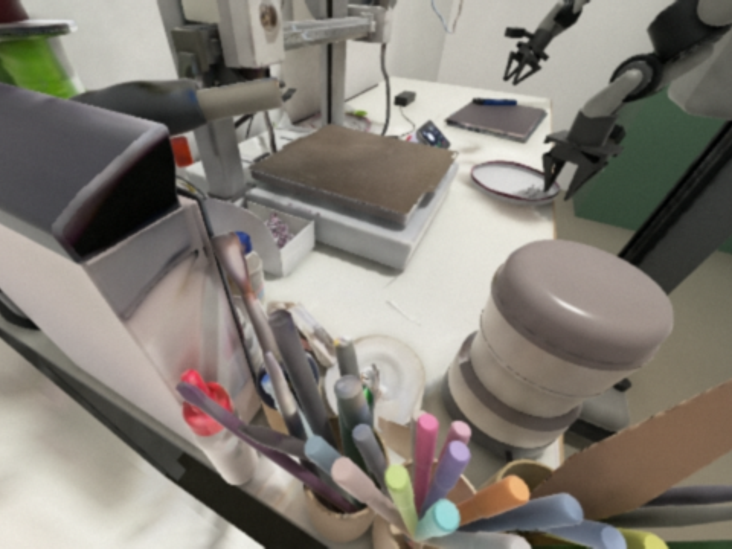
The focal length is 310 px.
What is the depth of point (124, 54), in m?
0.466
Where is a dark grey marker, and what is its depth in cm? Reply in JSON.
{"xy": [317, 418], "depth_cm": 18.2}
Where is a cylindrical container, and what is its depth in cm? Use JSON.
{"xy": [494, 401], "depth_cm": 24.3}
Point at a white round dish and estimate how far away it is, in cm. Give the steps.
Location: (499, 186)
Edges: (471, 169), (556, 197)
Size in pixels = sqrt((556 - 471)**2 + (197 - 169)**2) = 89 px
Physical size ~ 18.4 cm
Distance = focal length * physical size / size in pixels = 310 * 18.4 / 89 = 64.1 cm
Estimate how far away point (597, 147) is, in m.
0.509
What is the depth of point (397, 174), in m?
0.485
